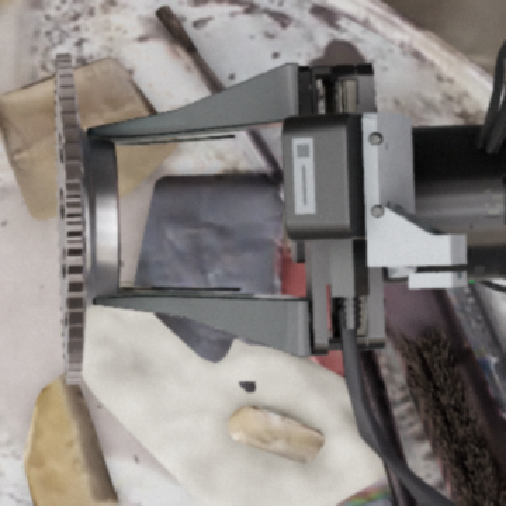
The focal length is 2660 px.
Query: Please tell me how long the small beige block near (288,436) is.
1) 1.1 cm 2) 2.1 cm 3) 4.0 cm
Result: 3
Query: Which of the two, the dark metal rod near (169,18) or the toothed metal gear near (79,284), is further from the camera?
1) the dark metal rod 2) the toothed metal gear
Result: 1
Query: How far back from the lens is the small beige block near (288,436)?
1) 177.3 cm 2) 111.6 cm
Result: 2
